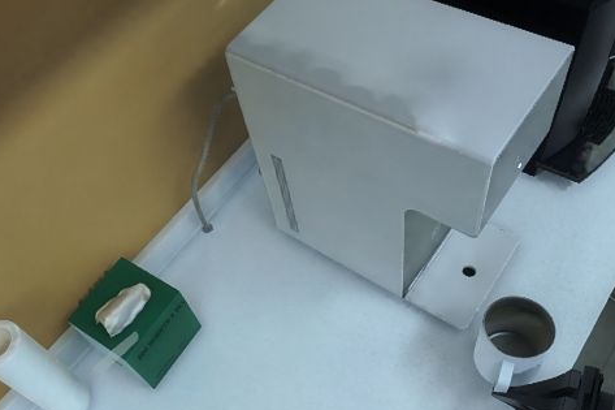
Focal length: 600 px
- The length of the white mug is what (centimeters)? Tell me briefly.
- I'd say 12.0 centimeters.
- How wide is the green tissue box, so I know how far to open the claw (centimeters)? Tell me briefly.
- Looks like 15.8 centimeters.
